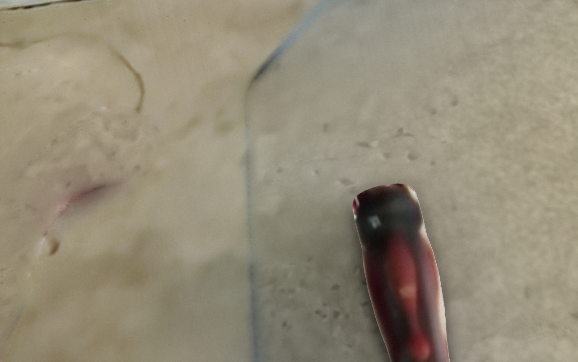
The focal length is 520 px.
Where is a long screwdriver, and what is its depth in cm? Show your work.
Position in the image: (409, 252)
Edge pixels: (366, 283), (437, 269)
Span in the image = sqrt((437 - 366)**2 + (283 - 269)**2) = 72 px
Actual span ~ 3.2 cm
Distance from the camera = focal length * actual span / span in the image = 520 * 3.2 / 72 = 23.1 cm
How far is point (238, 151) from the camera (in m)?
0.291
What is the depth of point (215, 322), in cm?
25.0
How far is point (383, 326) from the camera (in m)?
0.225
